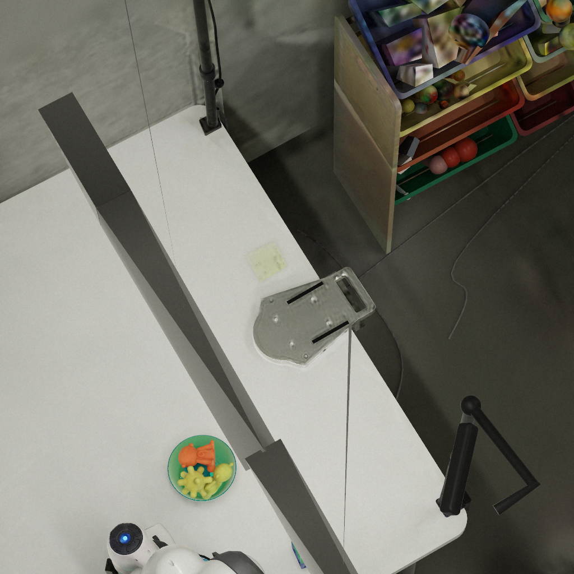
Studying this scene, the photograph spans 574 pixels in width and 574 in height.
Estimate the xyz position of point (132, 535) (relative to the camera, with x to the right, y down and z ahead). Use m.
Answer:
(-0.304, 0.488, 3.893)

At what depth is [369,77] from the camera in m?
4.651

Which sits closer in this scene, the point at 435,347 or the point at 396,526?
the point at 396,526

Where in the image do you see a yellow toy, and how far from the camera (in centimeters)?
(225, 472), 431.3 centimeters

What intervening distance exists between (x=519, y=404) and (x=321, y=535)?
2732mm

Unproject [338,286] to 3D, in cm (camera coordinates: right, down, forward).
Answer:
(11.9, -0.1, 454.7)

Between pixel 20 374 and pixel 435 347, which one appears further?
pixel 435 347

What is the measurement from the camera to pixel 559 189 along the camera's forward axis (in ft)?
17.830

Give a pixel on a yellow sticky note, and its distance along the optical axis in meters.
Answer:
[269, 259], 4.573 meters

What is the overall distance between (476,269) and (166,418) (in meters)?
1.250

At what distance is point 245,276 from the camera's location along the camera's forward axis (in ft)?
14.965

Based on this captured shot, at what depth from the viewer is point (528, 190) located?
213.98 inches

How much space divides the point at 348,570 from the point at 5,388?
2.084 metres

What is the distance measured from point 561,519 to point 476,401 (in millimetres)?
1471

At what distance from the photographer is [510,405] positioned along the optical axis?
17.093 ft

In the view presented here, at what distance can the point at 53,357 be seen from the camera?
449.7 centimetres

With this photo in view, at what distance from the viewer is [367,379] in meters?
4.463

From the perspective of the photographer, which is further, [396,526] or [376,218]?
[376,218]

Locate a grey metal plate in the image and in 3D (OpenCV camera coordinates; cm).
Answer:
(306,331), at (4.4, 10.1, 448.6)

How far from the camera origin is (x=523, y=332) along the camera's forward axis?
17.335 feet
